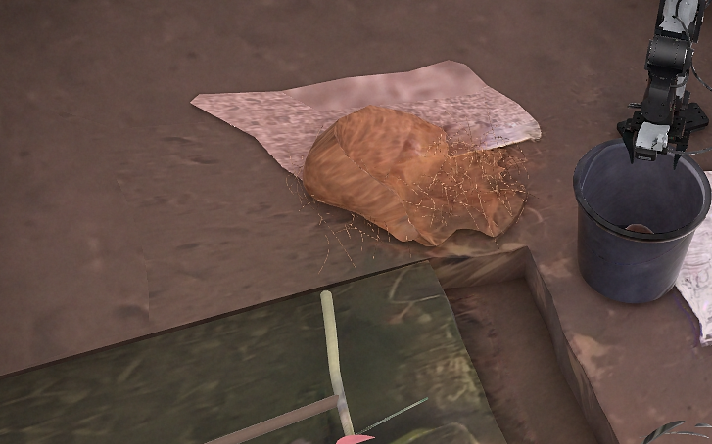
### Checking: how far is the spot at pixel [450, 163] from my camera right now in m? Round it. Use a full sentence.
The distance from the camera to the spot at pixel [450, 163] is 4.4 meters.

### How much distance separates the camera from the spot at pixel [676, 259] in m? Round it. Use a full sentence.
The distance between the lens and the spot at pixel [676, 259] is 4.0 meters.

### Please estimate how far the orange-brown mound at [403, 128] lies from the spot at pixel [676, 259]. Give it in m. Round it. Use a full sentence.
Between the orange-brown mound at [403, 128] and the spot at pixel [676, 259], the distance is 0.7 meters.

